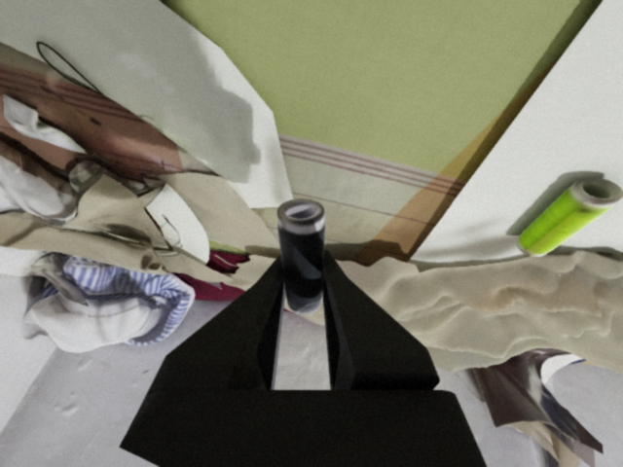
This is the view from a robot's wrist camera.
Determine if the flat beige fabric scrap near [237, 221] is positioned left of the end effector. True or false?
True.
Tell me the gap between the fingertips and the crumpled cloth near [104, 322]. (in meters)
0.29 metres.
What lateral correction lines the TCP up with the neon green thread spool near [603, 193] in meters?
0.18 metres to the right.
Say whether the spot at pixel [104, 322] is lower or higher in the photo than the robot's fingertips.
Lower.
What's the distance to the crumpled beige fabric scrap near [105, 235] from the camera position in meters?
0.24 metres.
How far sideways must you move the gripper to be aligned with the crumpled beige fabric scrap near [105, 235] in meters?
0.21 metres to the left.
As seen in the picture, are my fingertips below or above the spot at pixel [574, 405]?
Above.
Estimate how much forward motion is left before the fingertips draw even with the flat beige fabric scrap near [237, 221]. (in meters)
0.09 metres.
